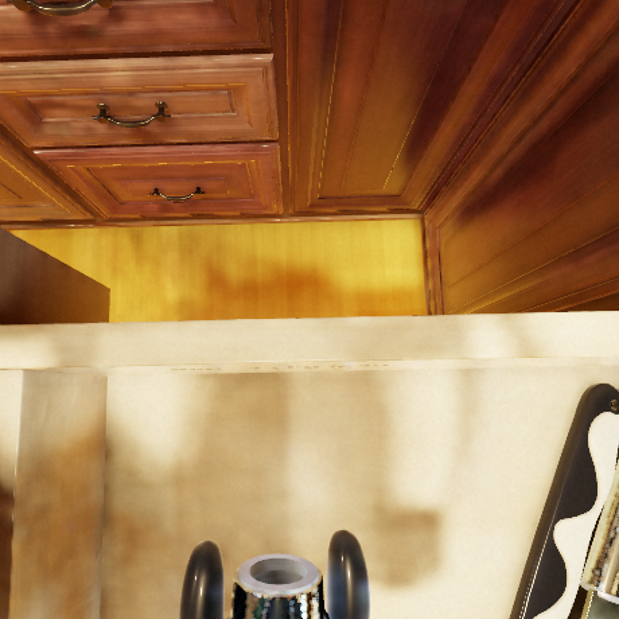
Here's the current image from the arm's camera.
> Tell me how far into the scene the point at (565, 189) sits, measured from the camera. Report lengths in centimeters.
45 centimeters.
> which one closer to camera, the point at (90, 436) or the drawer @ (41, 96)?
The point at (90, 436).
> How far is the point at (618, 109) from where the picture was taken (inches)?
15 inches.
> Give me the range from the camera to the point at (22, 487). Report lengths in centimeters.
14 centimeters.
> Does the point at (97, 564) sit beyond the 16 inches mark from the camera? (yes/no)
No.
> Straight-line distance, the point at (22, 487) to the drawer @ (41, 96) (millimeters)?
567 millimeters.
